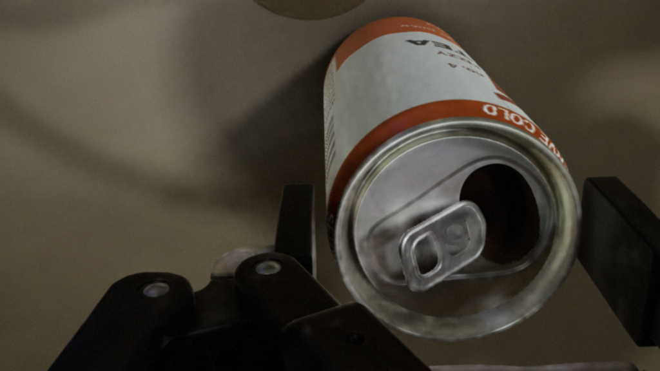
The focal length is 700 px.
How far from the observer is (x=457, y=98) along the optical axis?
0.497 feet

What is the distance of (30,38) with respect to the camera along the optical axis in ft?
0.875

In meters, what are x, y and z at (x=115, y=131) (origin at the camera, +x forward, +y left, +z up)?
(0.281, 0.086, 0.022)

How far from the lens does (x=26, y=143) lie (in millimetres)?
282

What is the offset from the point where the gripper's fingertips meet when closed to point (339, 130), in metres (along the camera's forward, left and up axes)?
(0.008, 0.025, 0.018)

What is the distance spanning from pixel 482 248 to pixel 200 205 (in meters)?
0.163

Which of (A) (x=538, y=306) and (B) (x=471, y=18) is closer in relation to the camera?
(A) (x=538, y=306)

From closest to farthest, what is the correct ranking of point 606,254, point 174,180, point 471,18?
point 606,254 → point 471,18 → point 174,180

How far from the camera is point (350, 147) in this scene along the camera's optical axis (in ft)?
0.513

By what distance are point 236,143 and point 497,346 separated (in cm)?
15.2

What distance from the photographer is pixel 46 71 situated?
0.891 feet

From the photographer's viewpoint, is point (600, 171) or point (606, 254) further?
point (600, 171)

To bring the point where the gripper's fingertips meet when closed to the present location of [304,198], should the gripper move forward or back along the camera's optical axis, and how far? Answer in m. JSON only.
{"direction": "back", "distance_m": 0.018}

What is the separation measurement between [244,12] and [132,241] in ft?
0.360

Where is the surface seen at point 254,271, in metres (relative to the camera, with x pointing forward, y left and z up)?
(0.116, 0.013, -0.014)

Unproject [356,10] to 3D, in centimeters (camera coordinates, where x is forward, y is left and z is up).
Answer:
(26.4, -1.0, 6.6)

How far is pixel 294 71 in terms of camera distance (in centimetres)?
27.3

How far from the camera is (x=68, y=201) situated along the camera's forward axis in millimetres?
292

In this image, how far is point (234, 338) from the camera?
0.375 feet

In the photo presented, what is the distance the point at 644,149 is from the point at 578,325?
86 mm

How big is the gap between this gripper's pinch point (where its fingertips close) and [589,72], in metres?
0.138

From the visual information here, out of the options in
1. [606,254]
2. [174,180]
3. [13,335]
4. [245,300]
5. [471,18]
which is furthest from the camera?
[13,335]

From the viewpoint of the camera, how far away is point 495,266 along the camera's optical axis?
0.159m

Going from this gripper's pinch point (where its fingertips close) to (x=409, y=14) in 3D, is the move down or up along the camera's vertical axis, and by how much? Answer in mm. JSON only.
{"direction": "up", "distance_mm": 69}

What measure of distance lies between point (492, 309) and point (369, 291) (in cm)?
3.0

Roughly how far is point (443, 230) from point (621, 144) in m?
0.169
